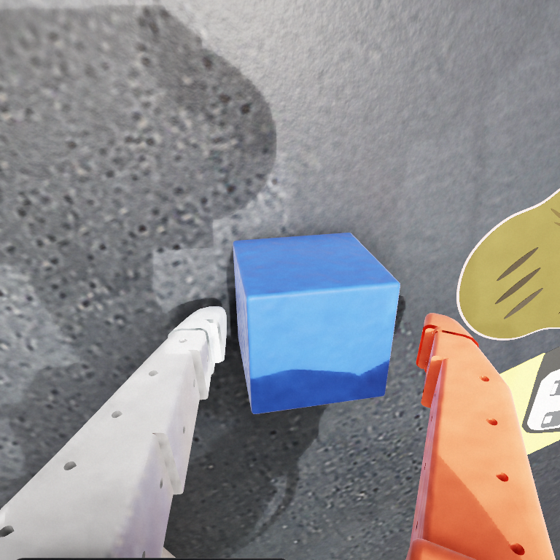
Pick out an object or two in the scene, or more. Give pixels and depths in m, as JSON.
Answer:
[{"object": "blue cube", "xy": [324, 323], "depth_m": 0.081}]

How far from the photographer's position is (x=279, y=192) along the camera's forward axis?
98 mm

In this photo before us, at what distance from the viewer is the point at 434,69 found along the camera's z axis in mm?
92

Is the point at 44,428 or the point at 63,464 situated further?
the point at 44,428

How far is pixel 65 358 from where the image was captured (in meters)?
0.107

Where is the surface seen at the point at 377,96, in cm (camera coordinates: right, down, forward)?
(2.1, -4.0, 9.3)

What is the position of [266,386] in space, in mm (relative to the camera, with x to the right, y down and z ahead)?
(-3, 21, 85)

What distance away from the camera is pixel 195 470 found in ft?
0.435

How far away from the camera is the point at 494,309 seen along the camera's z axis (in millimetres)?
126

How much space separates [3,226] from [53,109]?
2.8 centimetres

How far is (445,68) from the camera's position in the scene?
93mm

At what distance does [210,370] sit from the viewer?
0.092 metres

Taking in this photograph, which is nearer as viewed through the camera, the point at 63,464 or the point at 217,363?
the point at 63,464

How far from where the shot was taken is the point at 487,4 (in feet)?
0.291

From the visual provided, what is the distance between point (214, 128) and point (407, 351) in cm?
8.4

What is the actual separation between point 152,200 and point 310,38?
0.047 m

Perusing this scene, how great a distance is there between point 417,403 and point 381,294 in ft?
0.241

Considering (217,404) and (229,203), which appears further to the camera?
(217,404)
